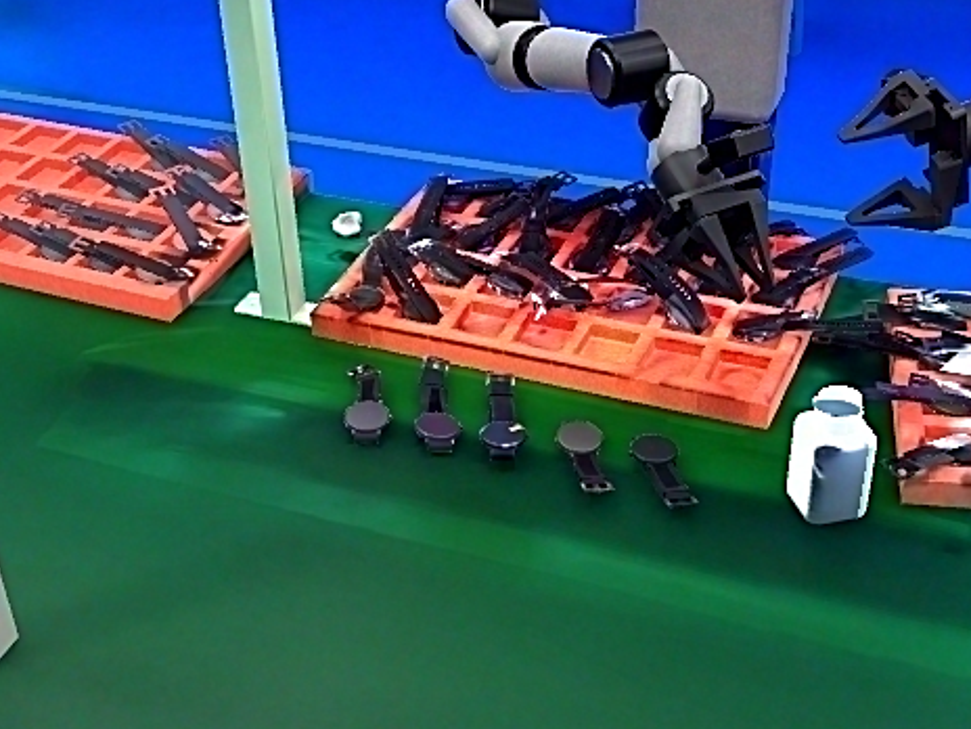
A straight line from the dark wristwatch at (503, 449) to the white bottle at (819, 493) would be 1 ft long.
